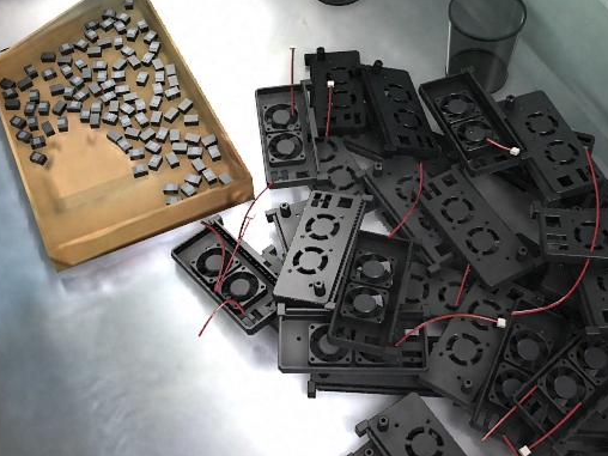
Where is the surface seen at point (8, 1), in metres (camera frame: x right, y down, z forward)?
(-0.379, -0.291, 1.203)

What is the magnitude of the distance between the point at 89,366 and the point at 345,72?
1.451 feet

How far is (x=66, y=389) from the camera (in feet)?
2.95

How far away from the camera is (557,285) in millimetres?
883

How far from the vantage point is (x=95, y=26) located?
1.16 metres

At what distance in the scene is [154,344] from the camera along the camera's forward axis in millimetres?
925

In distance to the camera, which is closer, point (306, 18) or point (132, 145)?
point (132, 145)

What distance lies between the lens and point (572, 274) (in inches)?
35.01

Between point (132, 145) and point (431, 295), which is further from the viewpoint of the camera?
point (132, 145)

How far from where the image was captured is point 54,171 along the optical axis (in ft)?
3.42

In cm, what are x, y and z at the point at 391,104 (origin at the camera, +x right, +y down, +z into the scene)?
(9.6, -13.5, 103.3)

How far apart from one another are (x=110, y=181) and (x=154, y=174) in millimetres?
49

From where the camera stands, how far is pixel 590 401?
0.85 metres

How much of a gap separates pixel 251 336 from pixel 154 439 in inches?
5.38

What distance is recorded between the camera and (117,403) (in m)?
0.89

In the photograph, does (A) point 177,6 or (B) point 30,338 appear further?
(A) point 177,6

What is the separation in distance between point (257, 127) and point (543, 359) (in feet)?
1.36

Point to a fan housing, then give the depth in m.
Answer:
(481,255), 0.917 m
